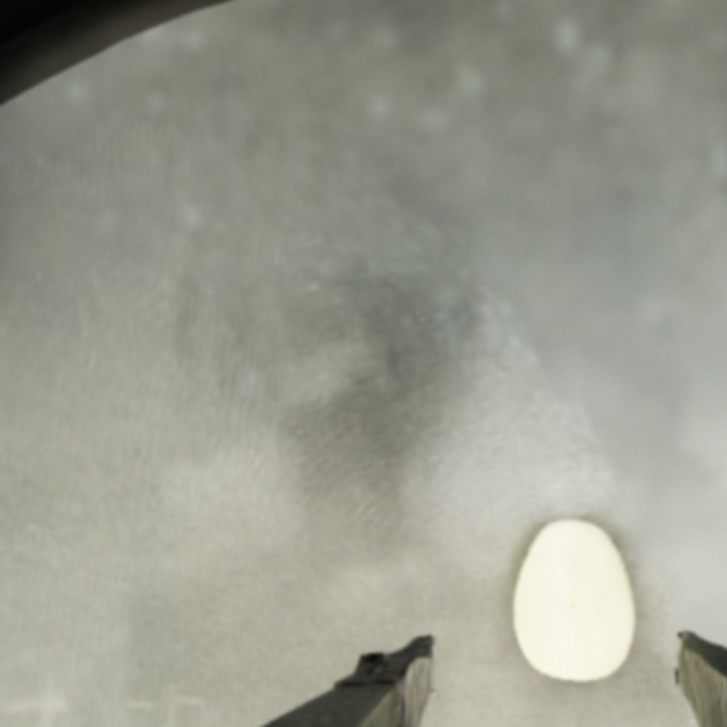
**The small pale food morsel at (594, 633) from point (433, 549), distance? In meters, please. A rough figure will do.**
It's about 0.06 meters.

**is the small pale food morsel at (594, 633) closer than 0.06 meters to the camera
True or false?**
False

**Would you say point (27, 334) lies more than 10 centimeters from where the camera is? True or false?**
True

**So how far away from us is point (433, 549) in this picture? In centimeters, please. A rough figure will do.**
About 16 centimeters from the camera.

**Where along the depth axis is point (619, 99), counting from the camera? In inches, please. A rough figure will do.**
6 inches from the camera.

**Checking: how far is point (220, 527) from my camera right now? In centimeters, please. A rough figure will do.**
Estimated at 19 centimeters.

